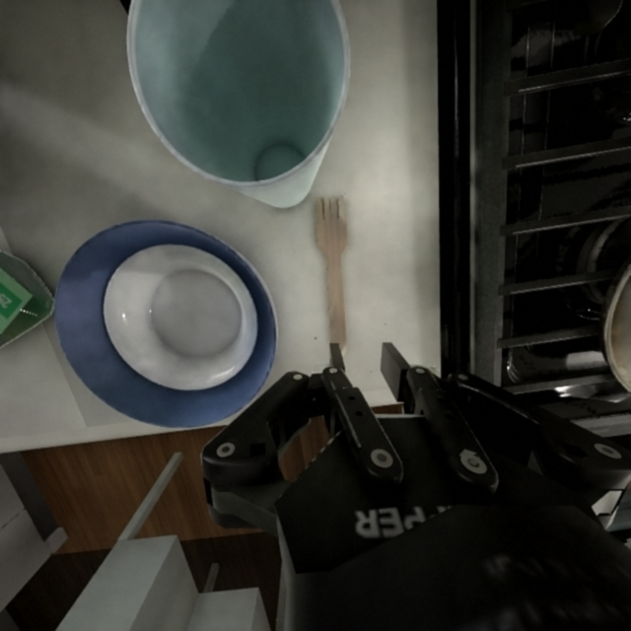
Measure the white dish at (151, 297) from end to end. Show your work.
Real span ≈ 13.7 cm
Opposite edges: (104, 317), (257, 317)
Span in the image = 257 - 104 = 153 px
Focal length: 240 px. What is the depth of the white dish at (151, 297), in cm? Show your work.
Depth = focal length · real span / span in the image = 240 · 13.7 / 153 = 21.5 cm
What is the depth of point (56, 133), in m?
0.210
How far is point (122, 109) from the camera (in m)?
0.206
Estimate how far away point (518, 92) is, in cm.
17.6
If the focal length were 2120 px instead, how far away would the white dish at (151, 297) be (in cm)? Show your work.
Depth = focal length · real span / span in the image = 2120 · 13.7 / 153 = 189.8 cm
